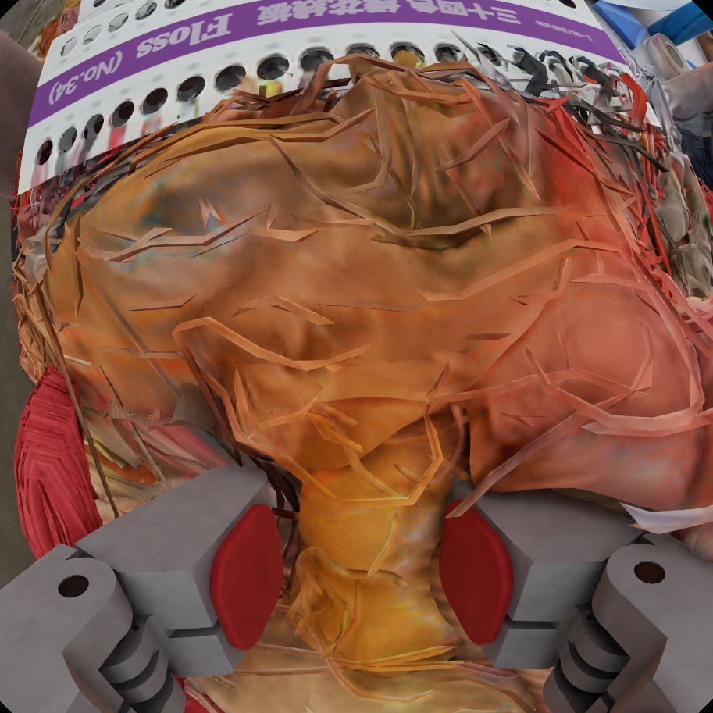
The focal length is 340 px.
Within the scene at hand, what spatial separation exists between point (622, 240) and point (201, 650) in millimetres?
127

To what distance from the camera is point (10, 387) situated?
644mm

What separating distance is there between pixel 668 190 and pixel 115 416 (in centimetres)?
25.5

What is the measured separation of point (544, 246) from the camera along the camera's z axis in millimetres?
62

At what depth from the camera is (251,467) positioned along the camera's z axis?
8.6cm

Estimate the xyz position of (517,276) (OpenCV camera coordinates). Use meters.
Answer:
(0.034, -0.017, 0.065)

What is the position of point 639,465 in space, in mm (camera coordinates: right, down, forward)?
(49, 19, 42)

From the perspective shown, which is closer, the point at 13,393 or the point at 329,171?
the point at 329,171

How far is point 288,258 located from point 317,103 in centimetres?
5.0

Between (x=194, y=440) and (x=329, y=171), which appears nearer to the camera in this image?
(x=329, y=171)

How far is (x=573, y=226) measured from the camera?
61 mm

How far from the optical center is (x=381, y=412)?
0.240ft

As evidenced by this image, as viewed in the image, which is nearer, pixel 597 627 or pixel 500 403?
pixel 597 627

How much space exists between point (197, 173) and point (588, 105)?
0.107 metres

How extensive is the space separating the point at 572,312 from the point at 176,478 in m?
0.165

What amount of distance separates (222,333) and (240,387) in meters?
0.014

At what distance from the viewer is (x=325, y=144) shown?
0.202ft

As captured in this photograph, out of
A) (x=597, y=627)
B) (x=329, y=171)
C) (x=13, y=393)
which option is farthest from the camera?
(x=13, y=393)

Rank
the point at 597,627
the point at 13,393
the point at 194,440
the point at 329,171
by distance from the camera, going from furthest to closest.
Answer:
1. the point at 13,393
2. the point at 194,440
3. the point at 329,171
4. the point at 597,627

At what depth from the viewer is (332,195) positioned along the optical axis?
2.53 inches

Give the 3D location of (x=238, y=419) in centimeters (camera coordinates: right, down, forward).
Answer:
(-2.9, 1.6, 7.9)

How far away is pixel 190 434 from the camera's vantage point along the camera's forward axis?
10.1 centimetres

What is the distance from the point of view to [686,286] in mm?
82
